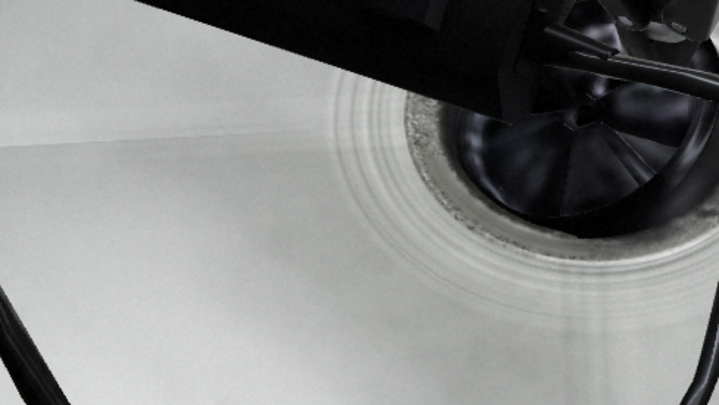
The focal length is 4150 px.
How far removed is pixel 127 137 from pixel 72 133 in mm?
17

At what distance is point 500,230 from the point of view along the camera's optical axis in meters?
1.22

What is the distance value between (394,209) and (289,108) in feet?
0.16

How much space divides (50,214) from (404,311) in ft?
0.36

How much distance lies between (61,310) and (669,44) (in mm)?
201

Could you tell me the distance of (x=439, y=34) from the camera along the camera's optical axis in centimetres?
95.4

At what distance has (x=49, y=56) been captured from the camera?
4.145 feet

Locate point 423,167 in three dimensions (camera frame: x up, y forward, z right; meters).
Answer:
(0.011, 1.234, 0.019)

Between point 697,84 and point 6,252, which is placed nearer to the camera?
point 697,84

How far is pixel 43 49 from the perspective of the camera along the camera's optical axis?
126.5 centimetres

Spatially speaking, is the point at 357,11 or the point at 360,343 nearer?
the point at 357,11

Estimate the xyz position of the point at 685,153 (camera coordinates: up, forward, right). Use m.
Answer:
(0.014, 1.215, 0.096)

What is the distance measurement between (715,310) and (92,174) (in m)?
0.34

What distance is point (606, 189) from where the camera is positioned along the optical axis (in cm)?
122.5

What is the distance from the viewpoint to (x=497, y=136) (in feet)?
4.12

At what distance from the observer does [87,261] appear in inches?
47.88

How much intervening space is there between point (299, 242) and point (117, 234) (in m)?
0.05

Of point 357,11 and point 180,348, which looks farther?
point 180,348

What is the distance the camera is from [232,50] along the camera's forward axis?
49.73 inches

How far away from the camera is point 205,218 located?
122.5 centimetres

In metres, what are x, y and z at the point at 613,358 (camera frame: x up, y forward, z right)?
(-0.045, 1.190, 0.073)
